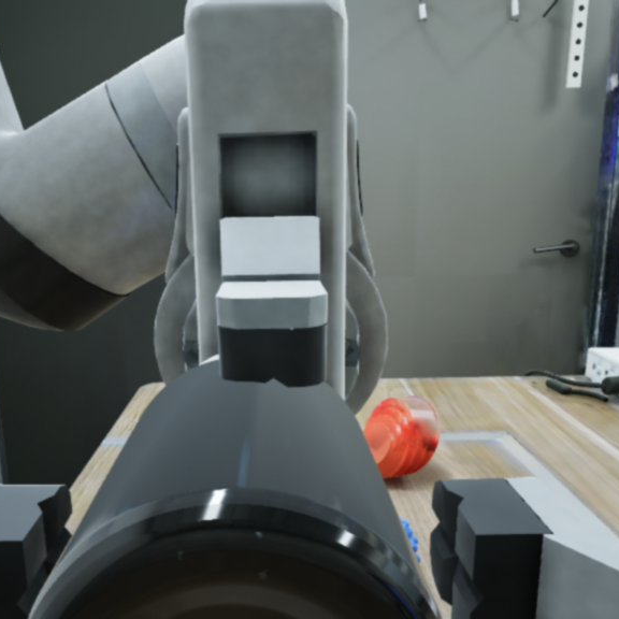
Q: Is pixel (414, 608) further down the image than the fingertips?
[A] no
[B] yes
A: [B]
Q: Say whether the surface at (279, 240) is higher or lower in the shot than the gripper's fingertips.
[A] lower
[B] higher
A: [B]
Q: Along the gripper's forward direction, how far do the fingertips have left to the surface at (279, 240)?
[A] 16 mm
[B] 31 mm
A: [B]
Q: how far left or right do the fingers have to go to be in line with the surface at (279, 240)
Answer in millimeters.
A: right 5 mm
